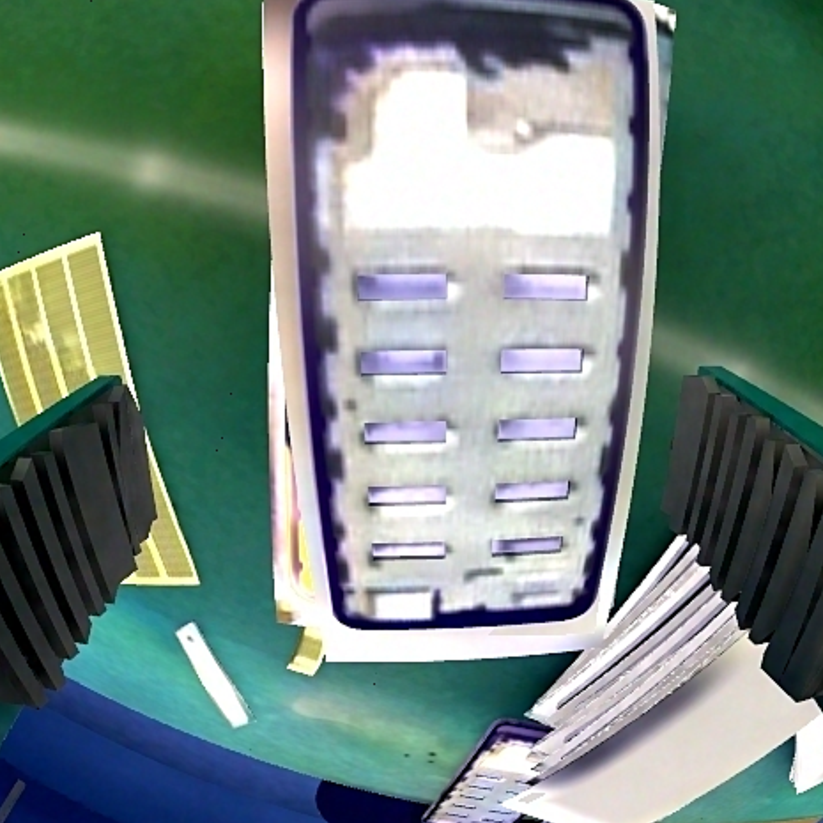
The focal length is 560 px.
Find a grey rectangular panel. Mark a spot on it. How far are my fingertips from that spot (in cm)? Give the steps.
Where the fingertips would meet: at (410, 450), depth ≈ 7.9 cm
Grey rectangular panel: at (439, 473), depth ≈ 13.1 cm
Forward = object depth − fingertip depth = 13.1 − 7.9 = 5.2 cm
Right of the fingertips ≈ 0.5 cm
Down from the fingertips ≈ 1.0 cm
Total distance = √(forward² + right² + down²) = √(5.2² + 0.5² + 1.0²) = 5.3 cm
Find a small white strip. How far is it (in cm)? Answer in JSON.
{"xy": [202, 661], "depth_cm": 31.6}
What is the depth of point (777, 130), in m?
0.200
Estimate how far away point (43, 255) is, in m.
0.234
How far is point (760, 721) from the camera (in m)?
0.194
